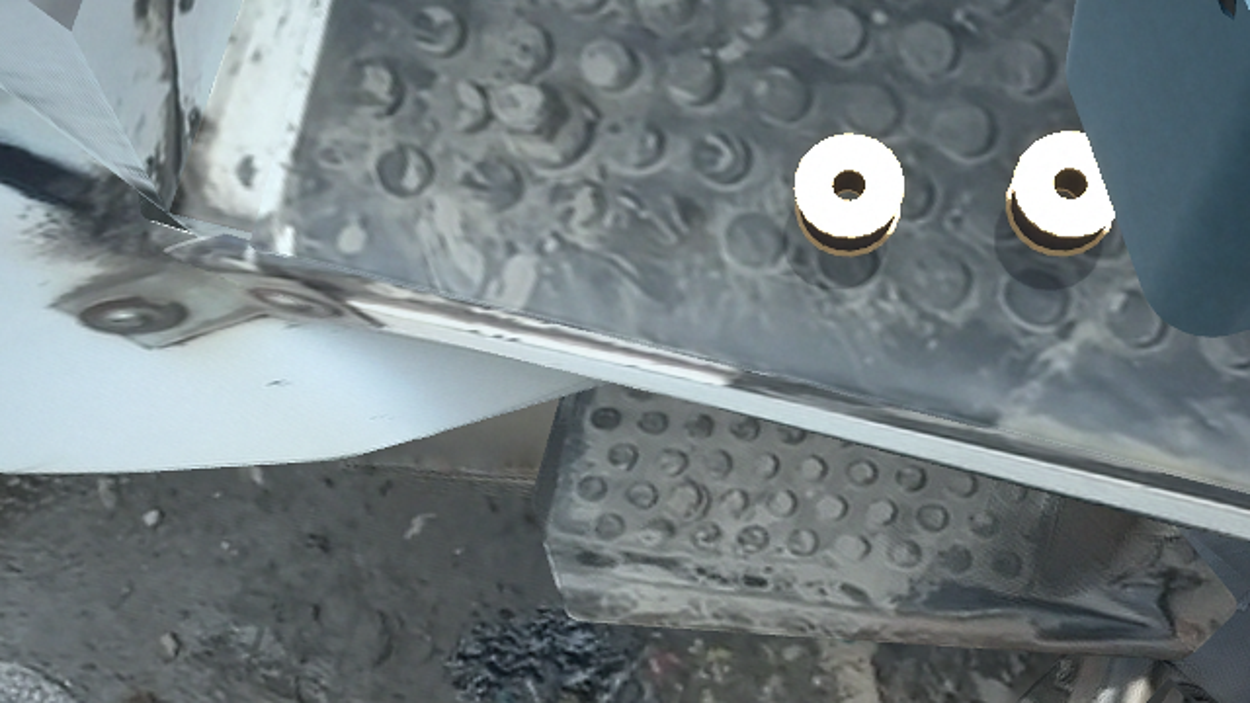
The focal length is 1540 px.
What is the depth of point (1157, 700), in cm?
124.0
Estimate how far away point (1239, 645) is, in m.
1.197
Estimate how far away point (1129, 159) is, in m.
0.181
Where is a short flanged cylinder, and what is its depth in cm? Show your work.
Pixel: (827, 231)
Edge pixels: (849, 135), (849, 255)
Size in pixels = 255 - 135 = 120 px
True size: about 3.0 cm
Distance = focal length * true size / size in pixels = 1540 * 3.0 / 120 = 38.5 cm
